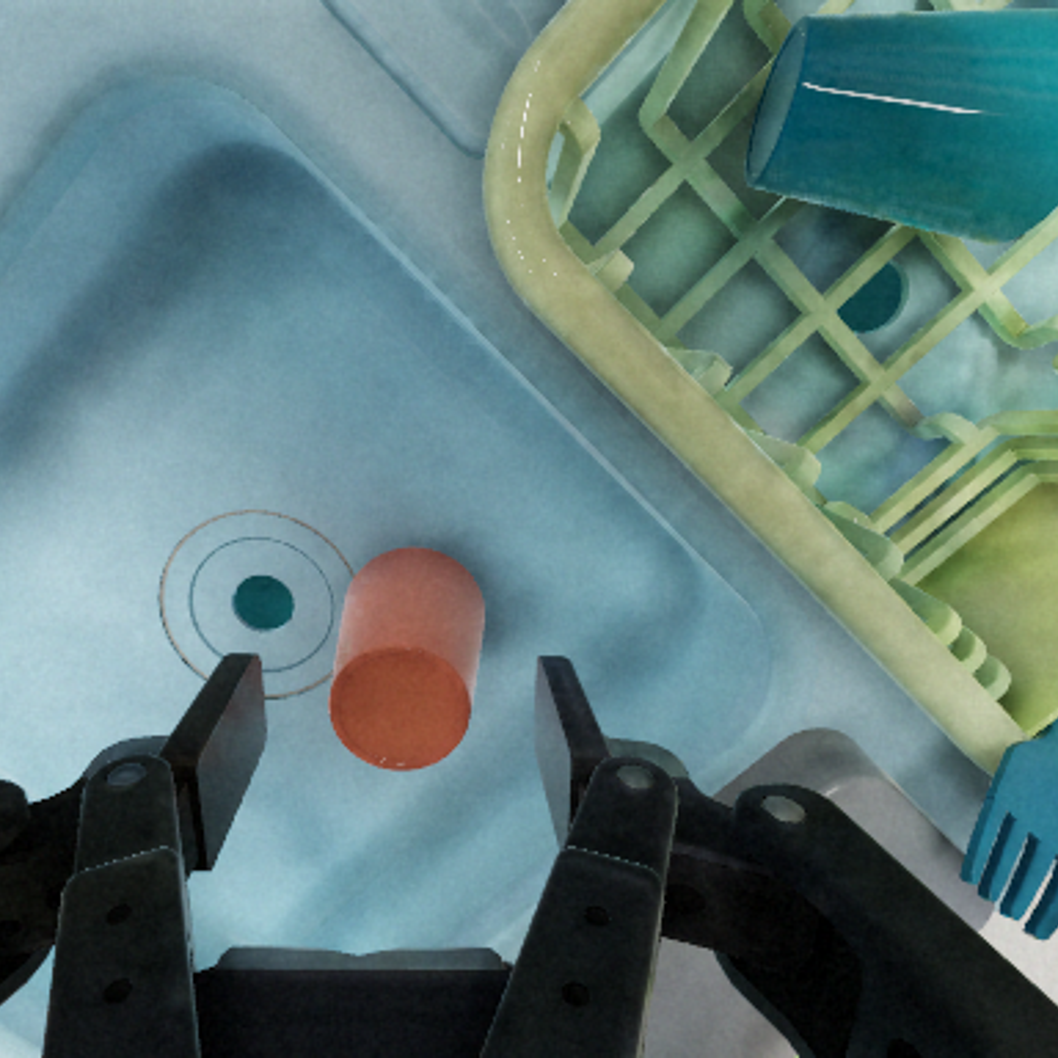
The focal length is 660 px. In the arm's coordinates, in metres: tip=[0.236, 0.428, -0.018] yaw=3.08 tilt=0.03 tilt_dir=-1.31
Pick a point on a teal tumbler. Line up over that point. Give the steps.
Teal tumbler: at (938, 114)
Where the gripper would land: (410, 599)
Error right in the image: about 0.100 m
Error up in the image: about 0.112 m
Image right, in the arm's axes = (cos(yaw), sin(yaw)) = (cos(3.08), sin(3.08)) = (-0.998, 0.062)
Image up, in the arm's axes = (-sin(yaw), cos(yaw)) = (-0.062, -0.998)
Move = error right * image right + error up * image up = 0.100 * (-0.998, 0.062) + 0.112 * (-0.062, -0.998) = (-0.107, -0.106) m
New position = tip + move = (0.236, 0.428) + (-0.107, -0.106) = (0.129, 0.322) m
Length of the move = sqrt((-0.107)^2 + (-0.106)^2) = 0.151 m
Already lined up (within 0.02 m)? 0.151 >= 0.02, so no
